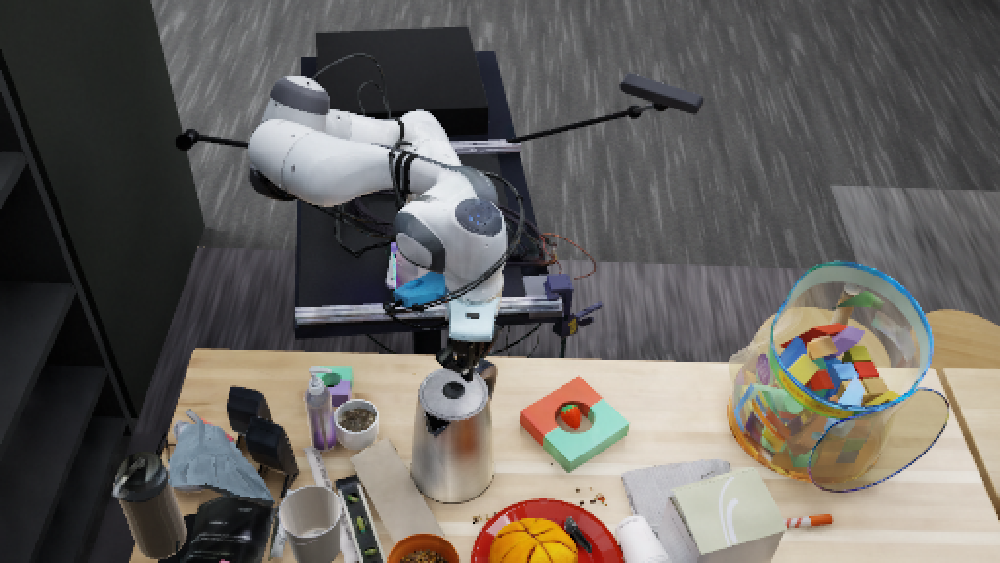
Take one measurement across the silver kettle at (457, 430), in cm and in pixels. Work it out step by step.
Real span ≈ 13.2 cm
Endpoints: (414, 429), (492, 432)
Span in pixels = √((492 − 414)² + (432 − 429)²) = 78 px
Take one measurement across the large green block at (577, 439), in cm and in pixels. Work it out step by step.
Real span ≈ 15.6 cm
Endpoints: (552, 457), (618, 413)
Span in pixels = √((618 − 552)² + (457 − 413)²) = 79 px
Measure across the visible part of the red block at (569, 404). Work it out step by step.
Real span ≈ 15.4 cm
Endpoints: (527, 430), (593, 390)
Span in pixels = √((593 − 527)² + (430 − 390)²) = 77 px
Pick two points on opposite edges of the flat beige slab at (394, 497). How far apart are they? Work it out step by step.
Real span ≈ 8.3 cm
Endpoints: (375, 509), (415, 485)
Span in pixels = √((415 − 375)² + (509 − 485)²) = 47 px
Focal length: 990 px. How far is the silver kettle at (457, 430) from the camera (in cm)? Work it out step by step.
Distance = focal length × real span / span in pixels = 990 × 13.2 / 78 = 167.5 cm
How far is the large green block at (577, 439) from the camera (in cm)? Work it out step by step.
Distance = focal length × real span / span in pixels = 990 × 15.6 / 79 = 195.5 cm
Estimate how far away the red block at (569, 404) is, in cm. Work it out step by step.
Distance = focal length × real span / span in pixels = 990 × 15.4 / 77 = 198.0 cm
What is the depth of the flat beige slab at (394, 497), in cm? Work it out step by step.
Distance = focal length × real span / span in pixels = 990 × 8.3 / 47 = 174.8 cm
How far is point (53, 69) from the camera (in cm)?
241.4
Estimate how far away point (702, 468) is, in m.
1.786
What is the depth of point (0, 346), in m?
2.420
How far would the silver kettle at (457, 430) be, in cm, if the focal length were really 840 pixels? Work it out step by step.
Distance = focal length × real span / span in pixels = 840 × 13.2 / 78 = 142.2 cm
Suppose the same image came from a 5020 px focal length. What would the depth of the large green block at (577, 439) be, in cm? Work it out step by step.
Distance = focal length × real span / span in pixels = 5020 × 15.6 / 79 = 991.3 cm
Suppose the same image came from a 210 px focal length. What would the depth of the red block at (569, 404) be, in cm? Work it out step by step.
Distance = focal length × real span / span in pixels = 210 × 15.4 / 77 = 42.0 cm
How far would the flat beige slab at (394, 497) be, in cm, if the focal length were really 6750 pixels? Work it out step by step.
Distance = focal length × real span / span in pixels = 6750 × 8.3 / 47 = 1192.0 cm
